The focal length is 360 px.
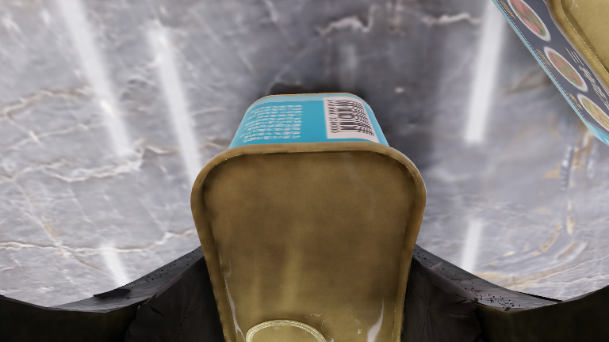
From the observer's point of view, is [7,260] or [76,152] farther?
[7,260]

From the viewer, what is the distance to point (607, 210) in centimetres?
14.5

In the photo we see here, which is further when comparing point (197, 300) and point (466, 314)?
point (197, 300)

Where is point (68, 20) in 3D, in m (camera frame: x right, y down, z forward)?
(-0.073, -0.047, 0.112)

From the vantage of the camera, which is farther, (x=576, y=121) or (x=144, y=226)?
(x=144, y=226)

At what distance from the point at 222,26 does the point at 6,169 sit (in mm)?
105

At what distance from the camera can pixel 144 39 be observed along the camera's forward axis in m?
0.114

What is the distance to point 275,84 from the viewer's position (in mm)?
121

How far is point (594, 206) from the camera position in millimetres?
144

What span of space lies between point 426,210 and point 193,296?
0.097 metres

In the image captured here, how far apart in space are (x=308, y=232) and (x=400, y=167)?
0.094 ft

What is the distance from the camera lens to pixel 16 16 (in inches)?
4.38

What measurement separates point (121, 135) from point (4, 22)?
0.047m

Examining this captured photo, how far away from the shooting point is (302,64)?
0.117 meters

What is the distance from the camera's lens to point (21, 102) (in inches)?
4.95

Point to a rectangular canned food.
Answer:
[335,274]

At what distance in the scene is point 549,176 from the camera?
138mm

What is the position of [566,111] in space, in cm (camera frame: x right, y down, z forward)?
(9.0, -2.1, 12.4)
